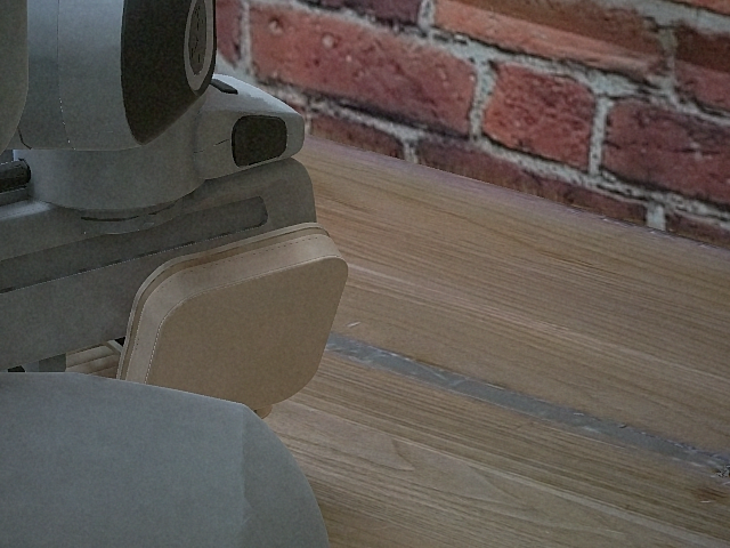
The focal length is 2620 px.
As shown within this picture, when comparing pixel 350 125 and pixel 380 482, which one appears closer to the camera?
pixel 380 482

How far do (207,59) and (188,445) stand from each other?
47.9 cm

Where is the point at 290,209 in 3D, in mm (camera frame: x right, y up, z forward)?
(-35, 30, 1231)

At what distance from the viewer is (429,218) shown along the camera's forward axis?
175.9 centimetres

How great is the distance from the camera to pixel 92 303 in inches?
46.81

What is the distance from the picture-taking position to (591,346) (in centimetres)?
157.9

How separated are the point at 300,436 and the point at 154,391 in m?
0.82

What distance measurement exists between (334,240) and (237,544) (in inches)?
43.81

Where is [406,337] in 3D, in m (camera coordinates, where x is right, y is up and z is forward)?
(0.025, -0.038, 1.591)

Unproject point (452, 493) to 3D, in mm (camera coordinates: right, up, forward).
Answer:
(47, -118, 1413)

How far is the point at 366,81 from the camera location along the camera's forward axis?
1.86 meters

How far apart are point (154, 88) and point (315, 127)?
2.834ft

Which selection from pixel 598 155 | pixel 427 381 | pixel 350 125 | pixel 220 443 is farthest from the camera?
pixel 350 125

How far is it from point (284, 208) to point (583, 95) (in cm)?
56.4

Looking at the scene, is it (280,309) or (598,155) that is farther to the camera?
(598,155)

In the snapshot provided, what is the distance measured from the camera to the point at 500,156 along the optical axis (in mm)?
1813

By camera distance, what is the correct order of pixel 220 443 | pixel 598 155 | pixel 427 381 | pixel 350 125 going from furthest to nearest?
pixel 350 125, pixel 598 155, pixel 427 381, pixel 220 443

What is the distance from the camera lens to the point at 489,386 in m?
1.53

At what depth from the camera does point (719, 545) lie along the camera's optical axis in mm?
1362

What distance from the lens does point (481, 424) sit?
1.49m

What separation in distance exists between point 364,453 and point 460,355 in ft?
0.45

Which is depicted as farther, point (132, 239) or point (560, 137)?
point (560, 137)

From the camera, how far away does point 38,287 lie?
116.9 centimetres
